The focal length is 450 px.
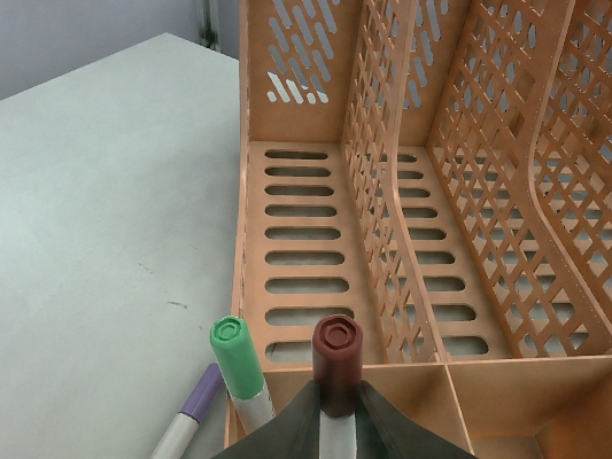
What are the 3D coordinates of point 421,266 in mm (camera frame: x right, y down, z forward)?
(81, 26, 311)

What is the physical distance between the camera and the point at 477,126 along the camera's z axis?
12.29 inches

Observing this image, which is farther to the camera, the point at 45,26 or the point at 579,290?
the point at 45,26

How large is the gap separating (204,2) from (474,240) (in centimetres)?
48.4

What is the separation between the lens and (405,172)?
40.5cm

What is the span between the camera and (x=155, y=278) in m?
0.30

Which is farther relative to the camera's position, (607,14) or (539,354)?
(607,14)

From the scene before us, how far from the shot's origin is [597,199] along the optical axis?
0.30 m

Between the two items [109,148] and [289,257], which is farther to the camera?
[109,148]

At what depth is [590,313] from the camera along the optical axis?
201 mm

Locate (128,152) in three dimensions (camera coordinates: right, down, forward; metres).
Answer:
(-0.152, -0.066, 0.395)

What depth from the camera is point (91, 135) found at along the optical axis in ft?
1.33

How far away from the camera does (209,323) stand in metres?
0.28

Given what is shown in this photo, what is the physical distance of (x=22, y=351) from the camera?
0.859ft

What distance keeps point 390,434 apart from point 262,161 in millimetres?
329

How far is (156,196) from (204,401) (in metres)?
0.18

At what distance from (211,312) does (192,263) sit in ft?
0.14
